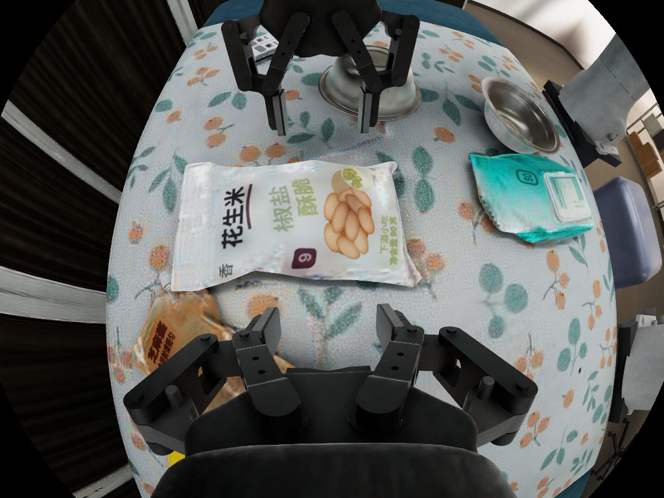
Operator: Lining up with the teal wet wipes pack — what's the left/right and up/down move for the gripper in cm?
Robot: 24.2 right, 10.0 up
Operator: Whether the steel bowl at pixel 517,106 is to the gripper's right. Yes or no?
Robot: yes
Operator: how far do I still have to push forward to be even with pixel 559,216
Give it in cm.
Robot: 3.6
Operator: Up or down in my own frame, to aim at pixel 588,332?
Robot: down
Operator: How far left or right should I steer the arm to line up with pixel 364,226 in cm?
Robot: 2.5 right
